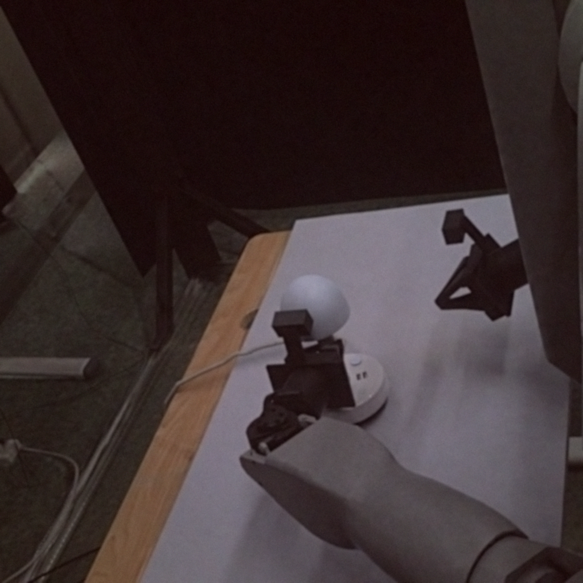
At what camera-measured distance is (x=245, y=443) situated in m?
1.309

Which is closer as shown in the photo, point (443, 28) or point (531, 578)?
point (531, 578)

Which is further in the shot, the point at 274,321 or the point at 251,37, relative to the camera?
the point at 251,37

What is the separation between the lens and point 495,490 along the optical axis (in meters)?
1.111

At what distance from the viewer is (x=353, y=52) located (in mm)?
2363

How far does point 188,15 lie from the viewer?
243.6cm

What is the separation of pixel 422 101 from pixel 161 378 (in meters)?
0.974

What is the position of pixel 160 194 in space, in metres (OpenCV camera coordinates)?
(-0.355, -0.262, 2.602)

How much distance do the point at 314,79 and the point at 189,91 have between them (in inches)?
14.35

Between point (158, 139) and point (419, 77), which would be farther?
point (158, 139)

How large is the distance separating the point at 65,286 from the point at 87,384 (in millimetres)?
563

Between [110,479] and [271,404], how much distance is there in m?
1.277

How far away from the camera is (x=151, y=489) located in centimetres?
132.6

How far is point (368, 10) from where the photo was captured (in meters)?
2.267

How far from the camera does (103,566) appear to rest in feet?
4.069

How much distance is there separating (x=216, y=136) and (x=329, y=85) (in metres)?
0.393

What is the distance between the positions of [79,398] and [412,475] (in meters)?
1.767

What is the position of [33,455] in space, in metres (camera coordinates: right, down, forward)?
(-0.650, 0.414, 2.418)

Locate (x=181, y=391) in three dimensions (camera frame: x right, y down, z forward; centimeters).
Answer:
(-17.0, 15.4, 147.8)

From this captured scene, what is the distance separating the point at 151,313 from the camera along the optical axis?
276.6cm

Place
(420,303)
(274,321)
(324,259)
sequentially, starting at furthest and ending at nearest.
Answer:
(324,259) > (420,303) > (274,321)

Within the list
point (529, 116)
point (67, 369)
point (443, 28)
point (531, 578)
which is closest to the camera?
point (529, 116)

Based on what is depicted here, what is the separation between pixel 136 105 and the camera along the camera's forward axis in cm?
246.2
